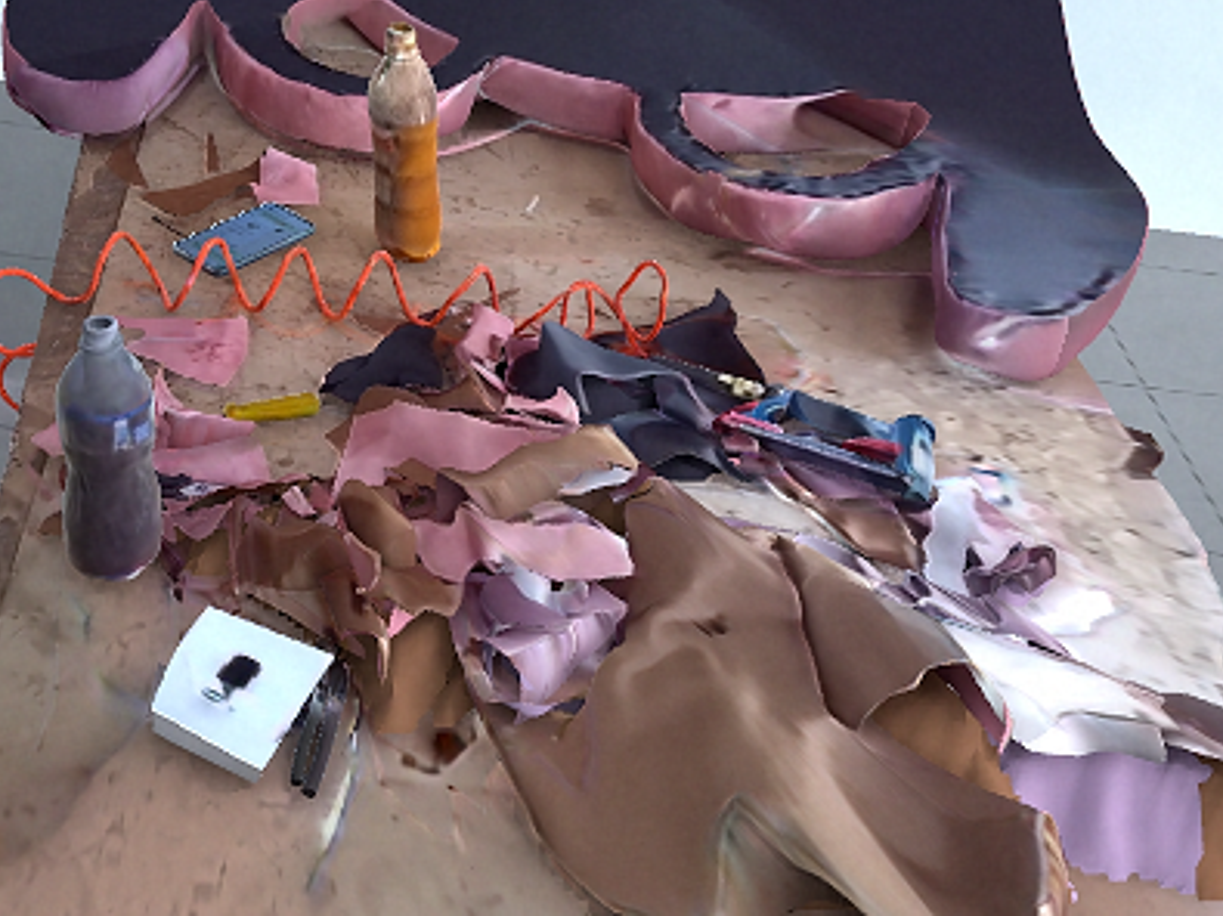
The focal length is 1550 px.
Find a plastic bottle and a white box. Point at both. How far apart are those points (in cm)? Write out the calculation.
Plastic bottle: at (97, 375), depth ≈ 123.6 cm
White box: at (199, 694), depth ≈ 120.1 cm
Gap in the image plane ≈ 26.3 cm
Depth gap = 123.6 - 120.1 = 3.5 cm
Distance = √(gap in the image plane² + depth gap²) = √(26.3² + 3.5²) = 26.5 cm
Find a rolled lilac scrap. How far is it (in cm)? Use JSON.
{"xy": [530, 651], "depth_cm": 126.0}
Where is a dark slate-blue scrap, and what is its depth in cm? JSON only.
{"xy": [558, 351], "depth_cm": 161.1}
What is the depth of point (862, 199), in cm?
193.3
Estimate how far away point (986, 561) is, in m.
1.519
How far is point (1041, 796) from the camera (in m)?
1.275
